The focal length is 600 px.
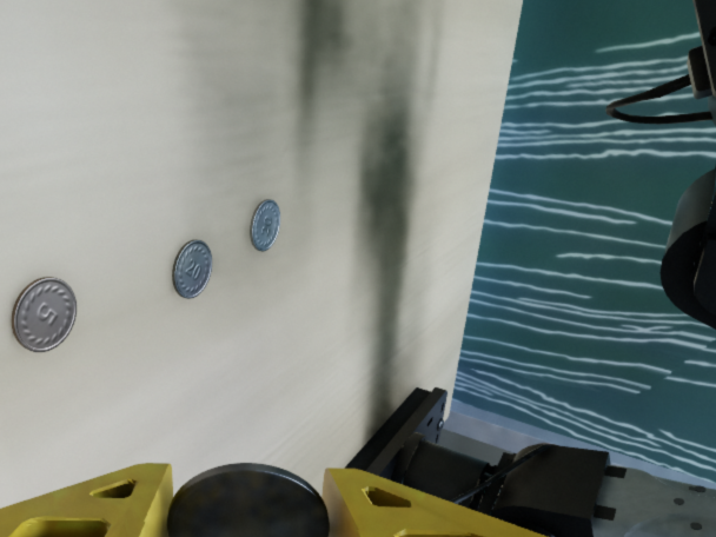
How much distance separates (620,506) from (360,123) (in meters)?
0.29

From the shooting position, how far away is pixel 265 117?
0.866ft

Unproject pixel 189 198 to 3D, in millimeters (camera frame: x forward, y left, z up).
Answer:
(225, 66, 27)

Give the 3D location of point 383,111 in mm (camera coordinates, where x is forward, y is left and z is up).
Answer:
(379, -10, 92)

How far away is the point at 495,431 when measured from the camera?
767 millimetres

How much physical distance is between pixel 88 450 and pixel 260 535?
0.14 m

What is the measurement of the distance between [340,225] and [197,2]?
16.9 cm

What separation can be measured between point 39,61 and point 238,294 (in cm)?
14.1

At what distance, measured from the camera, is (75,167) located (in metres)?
0.17

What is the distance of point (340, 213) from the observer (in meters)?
0.35

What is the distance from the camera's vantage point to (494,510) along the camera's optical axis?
0.44 meters

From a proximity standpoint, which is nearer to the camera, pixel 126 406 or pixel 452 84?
pixel 126 406

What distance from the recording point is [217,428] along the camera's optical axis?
0.28 metres

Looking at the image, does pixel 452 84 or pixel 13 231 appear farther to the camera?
pixel 452 84

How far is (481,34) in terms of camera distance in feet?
1.71

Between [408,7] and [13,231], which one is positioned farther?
[408,7]

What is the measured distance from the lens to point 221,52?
0.23 m
